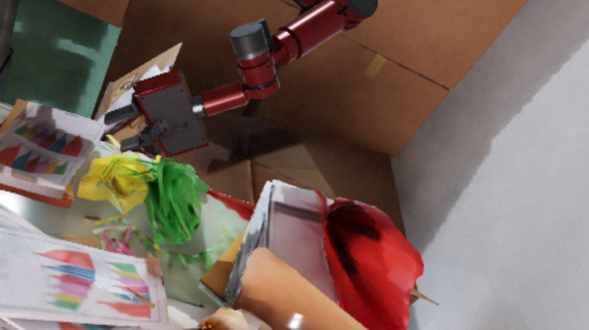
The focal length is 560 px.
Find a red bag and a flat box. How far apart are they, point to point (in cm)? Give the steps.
Red bag: at (375, 283), depth ≈ 100.3 cm
Flat box: at (38, 130), depth ≈ 107.1 cm
Gap across the image ≈ 69.0 cm
Depth gap = 107.1 − 100.3 = 6.8 cm
Distance = √(gap across the image² + depth gap²) = √(69.0² + 6.8²) = 69.3 cm
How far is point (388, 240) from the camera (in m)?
1.05
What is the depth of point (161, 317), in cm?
84.7
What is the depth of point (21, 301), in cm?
74.9
